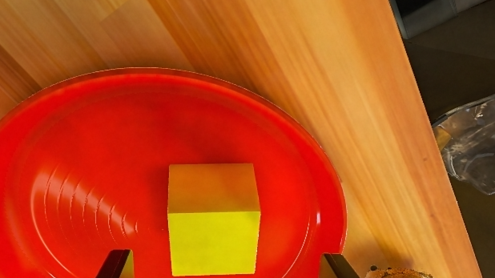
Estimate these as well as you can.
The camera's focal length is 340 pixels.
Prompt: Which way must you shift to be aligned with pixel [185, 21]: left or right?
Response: left

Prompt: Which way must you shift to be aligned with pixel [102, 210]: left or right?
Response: left

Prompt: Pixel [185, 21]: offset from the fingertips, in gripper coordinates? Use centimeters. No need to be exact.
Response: 2 cm to the left, 9 cm up, 3 cm forward

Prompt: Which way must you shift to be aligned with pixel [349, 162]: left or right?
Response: right

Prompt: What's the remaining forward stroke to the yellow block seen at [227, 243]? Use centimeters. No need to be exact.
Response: 3 cm

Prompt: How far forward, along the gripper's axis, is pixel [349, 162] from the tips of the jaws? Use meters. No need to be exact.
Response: 0.05 m

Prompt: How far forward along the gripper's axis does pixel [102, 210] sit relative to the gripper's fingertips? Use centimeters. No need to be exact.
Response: 6 cm

